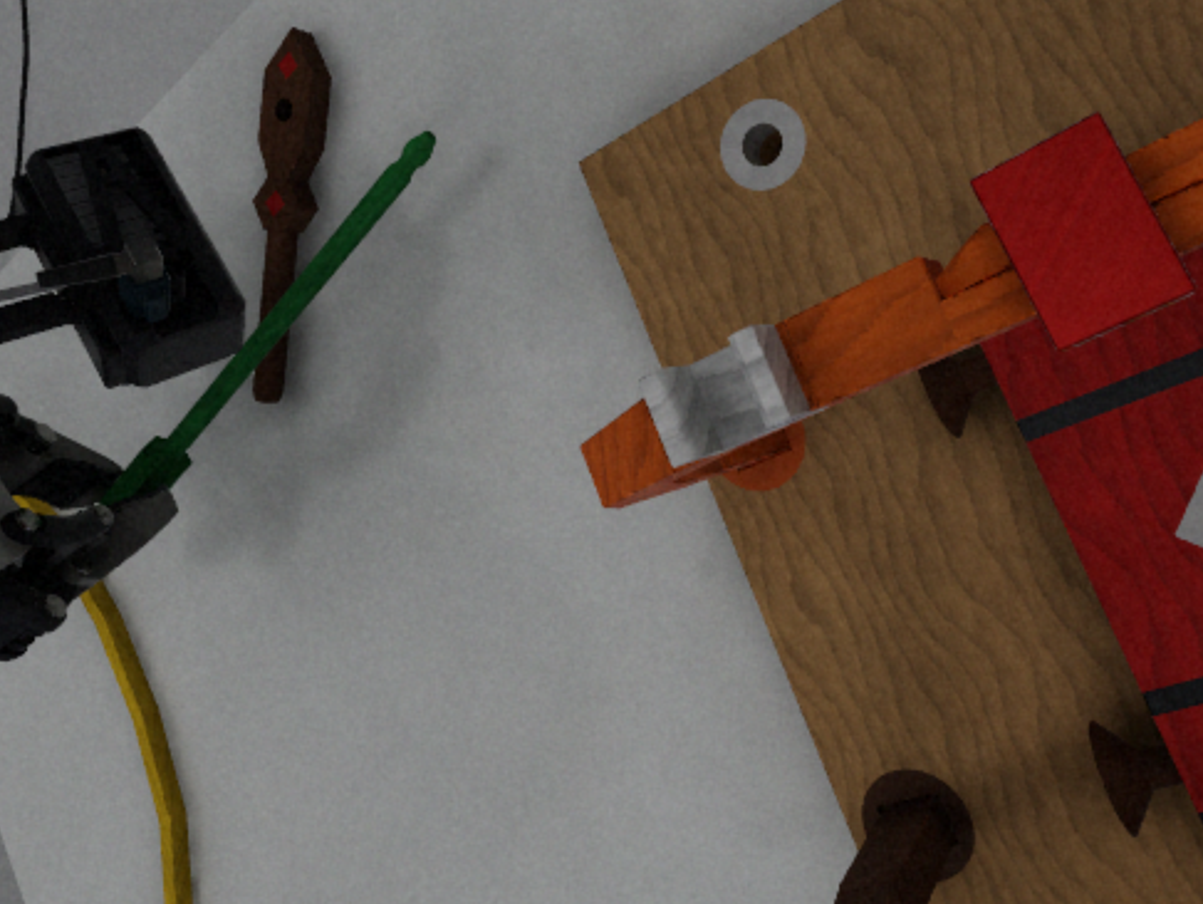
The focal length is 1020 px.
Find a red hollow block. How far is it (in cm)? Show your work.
Position in the image: (1127, 273)
Edge pixels: (1035, 144), (1128, 323)
Apparent span = sqrt((1128 - 1035)^2 + (323 - 144)^2) = 202 px
Physical span: about 2.0 cm
Distance = focal length * physical span / apparent span = 1020 * 2.0 / 202 = 10.1 cm
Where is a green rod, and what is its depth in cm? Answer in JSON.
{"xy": [167, 461], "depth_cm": 36.4}
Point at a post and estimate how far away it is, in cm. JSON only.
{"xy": [293, 78], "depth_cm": 36.8}
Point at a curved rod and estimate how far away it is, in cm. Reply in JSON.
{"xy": [110, 625], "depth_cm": 42.7}
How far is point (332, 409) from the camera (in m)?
0.377
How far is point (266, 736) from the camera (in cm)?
39.7
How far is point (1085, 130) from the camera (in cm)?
10.1
